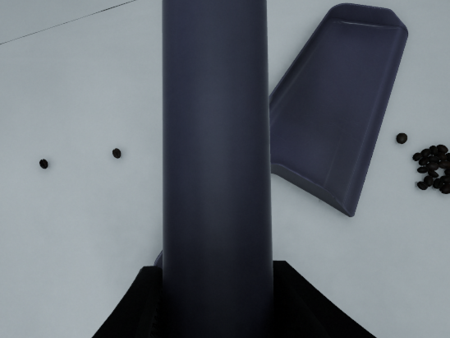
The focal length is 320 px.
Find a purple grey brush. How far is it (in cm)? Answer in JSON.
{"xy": [203, 223], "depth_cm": 7.2}
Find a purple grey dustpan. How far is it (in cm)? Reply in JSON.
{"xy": [337, 142], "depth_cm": 30.3}
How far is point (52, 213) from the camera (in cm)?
30.8
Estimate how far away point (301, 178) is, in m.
0.276
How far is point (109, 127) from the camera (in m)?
0.335
